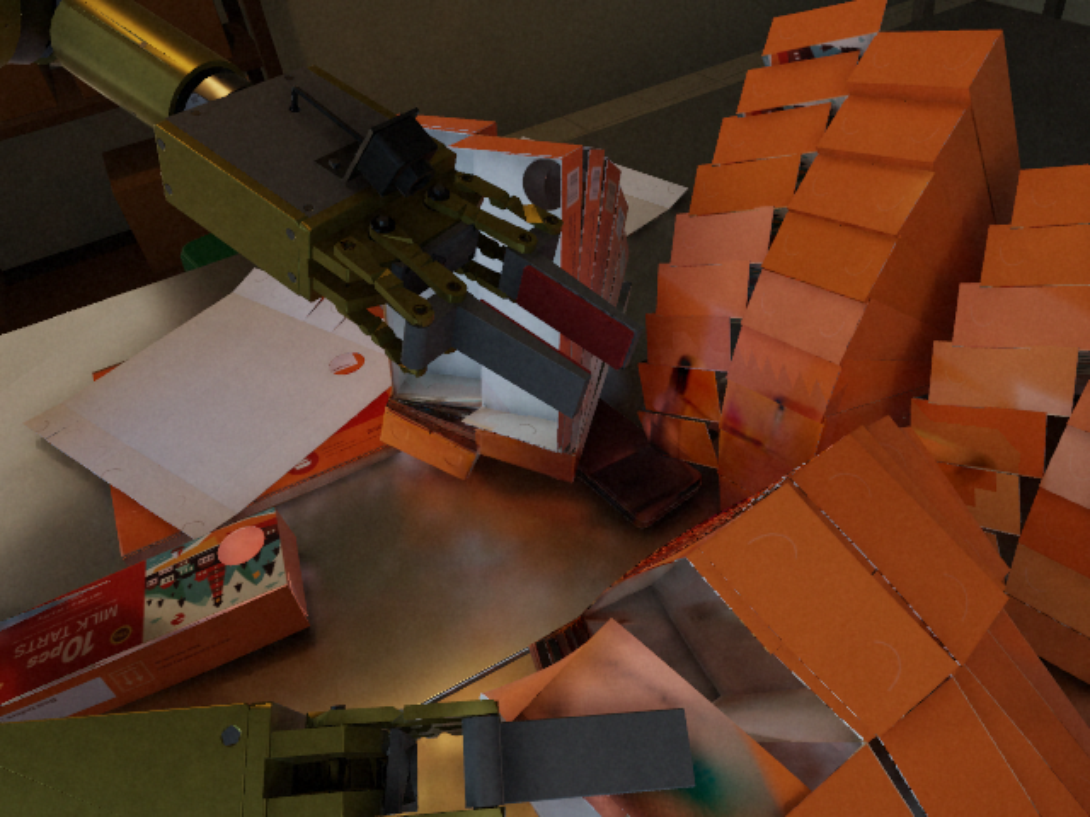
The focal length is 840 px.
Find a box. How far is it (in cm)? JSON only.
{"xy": [225, 617], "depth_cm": 66.0}
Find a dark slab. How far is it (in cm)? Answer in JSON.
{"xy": [627, 477], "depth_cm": 76.4}
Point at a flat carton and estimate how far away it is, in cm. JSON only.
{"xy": [365, 436], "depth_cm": 84.8}
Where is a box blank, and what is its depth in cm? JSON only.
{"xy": [240, 361], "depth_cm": 96.7}
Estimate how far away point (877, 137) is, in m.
0.596
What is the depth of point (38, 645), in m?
0.664
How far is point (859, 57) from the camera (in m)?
0.651
